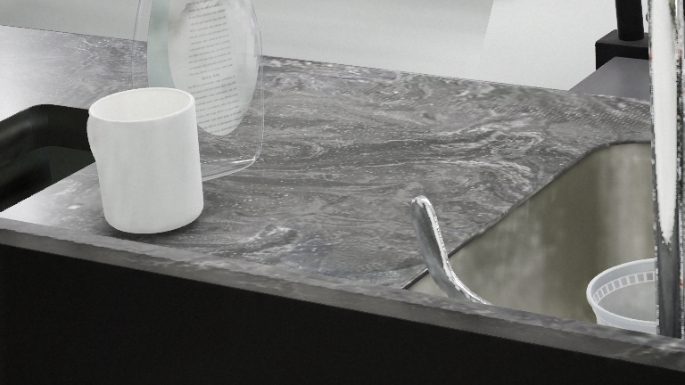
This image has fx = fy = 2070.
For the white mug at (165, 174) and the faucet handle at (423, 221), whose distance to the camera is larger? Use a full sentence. Of the white mug at (165, 174) and the faucet handle at (423, 221), the more remote from the camera is the white mug.
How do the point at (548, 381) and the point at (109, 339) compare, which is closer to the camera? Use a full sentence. Comparing the point at (548, 381) and the point at (109, 339), the smaller distance from the camera belongs to the point at (548, 381).
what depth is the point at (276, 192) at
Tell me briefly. The depth at the point at (276, 192) is 1.57 m.
